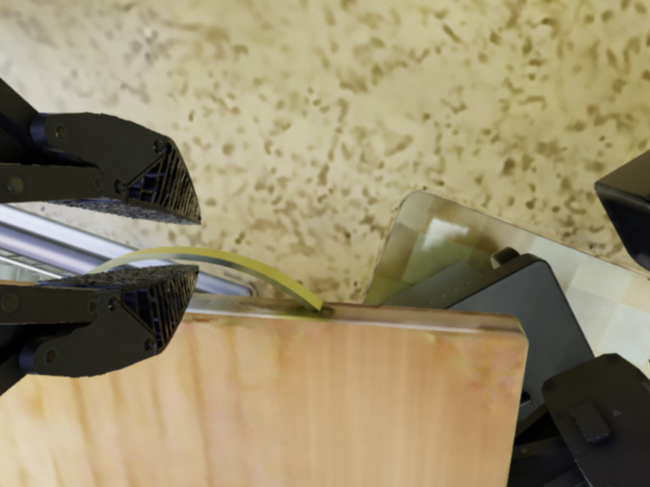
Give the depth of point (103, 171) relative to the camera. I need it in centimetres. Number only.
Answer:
12.2
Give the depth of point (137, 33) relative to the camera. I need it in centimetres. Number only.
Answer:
33.4
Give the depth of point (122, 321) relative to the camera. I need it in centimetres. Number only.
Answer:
13.3
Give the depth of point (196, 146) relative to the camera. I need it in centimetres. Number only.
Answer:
34.6
